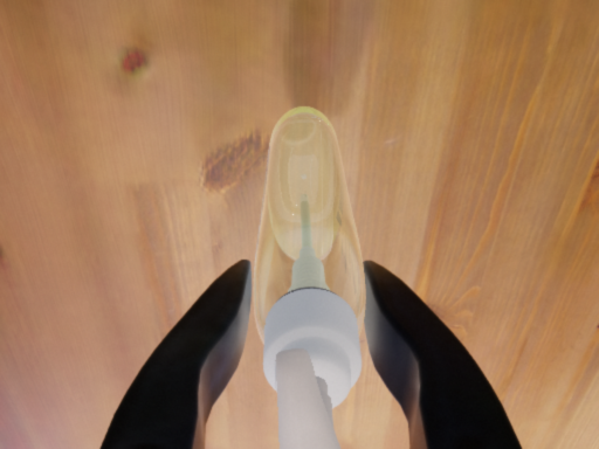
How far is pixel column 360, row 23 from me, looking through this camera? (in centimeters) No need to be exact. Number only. 28
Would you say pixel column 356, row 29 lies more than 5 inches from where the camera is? yes
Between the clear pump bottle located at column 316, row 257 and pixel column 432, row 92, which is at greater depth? pixel column 432, row 92
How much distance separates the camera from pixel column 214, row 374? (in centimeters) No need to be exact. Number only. 15
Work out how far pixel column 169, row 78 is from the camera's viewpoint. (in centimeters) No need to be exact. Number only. 30
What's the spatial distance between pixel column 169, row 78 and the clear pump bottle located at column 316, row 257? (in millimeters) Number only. 181
